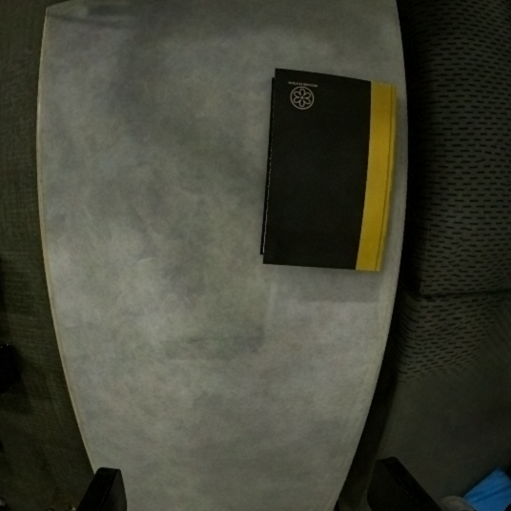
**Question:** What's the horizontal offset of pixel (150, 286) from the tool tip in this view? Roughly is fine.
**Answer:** Looks like 11 centimetres left.

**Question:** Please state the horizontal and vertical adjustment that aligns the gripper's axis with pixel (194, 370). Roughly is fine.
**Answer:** You'd move 5 centimetres left and 12 centimetres down.

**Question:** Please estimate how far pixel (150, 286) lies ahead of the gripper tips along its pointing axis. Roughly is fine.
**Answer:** 38 centimetres.

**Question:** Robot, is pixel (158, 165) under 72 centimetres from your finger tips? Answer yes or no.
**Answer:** yes

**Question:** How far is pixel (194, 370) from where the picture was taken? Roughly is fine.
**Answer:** It's about 50 centimetres away.

